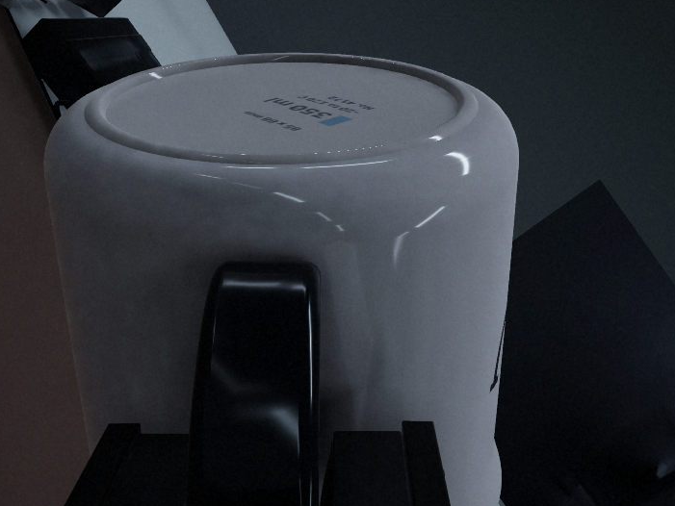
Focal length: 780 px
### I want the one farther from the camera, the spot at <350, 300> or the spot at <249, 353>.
the spot at <350, 300>

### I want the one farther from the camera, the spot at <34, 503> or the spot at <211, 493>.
the spot at <34, 503>

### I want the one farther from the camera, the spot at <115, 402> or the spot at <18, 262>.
the spot at <18, 262>

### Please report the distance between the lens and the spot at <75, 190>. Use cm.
approx. 12.2 cm

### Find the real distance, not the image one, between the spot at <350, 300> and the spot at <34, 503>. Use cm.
approx. 46.8 cm

